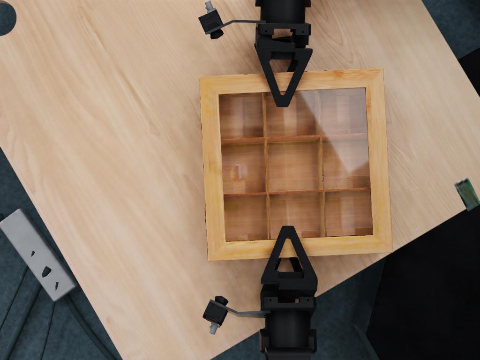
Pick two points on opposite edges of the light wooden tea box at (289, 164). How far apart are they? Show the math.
Physical size ≈ 22.8 cm
Endpoints: (203, 168), (388, 160)
Size in pixels = √((388 - 203)² + (168 - 160)²) = 185 px
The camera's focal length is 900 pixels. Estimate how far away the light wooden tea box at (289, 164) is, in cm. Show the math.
Distance from the camera = focal length × physical size / size in pixels = 900 × 22.8 / 185 = 110.9 cm
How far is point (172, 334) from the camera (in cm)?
121.5
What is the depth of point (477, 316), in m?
1.58
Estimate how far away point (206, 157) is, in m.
1.11
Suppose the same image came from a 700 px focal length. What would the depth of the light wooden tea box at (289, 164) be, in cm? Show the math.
Distance from the camera = focal length × physical size / size in pixels = 700 × 22.8 / 185 = 86.3 cm
